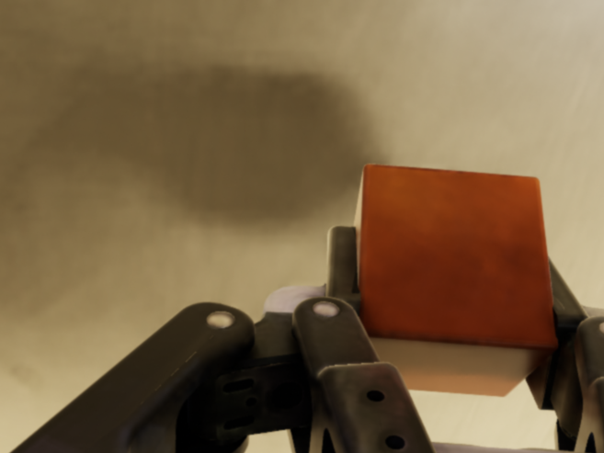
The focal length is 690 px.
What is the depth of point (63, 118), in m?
0.211
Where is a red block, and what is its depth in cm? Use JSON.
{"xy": [438, 310], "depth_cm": 13.5}
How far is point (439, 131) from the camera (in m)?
0.212
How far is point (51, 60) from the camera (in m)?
0.203
